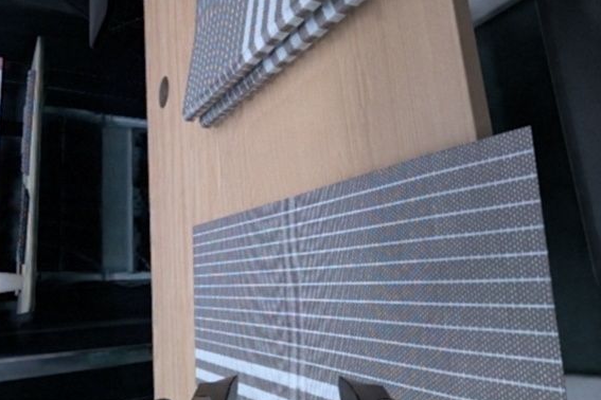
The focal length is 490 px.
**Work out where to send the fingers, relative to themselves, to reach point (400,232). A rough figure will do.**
right: 7cm, up: 7cm, forward: 8cm

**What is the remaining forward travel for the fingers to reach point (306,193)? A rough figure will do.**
18cm

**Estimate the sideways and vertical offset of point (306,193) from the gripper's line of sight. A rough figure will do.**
right: 2cm, up: 10cm

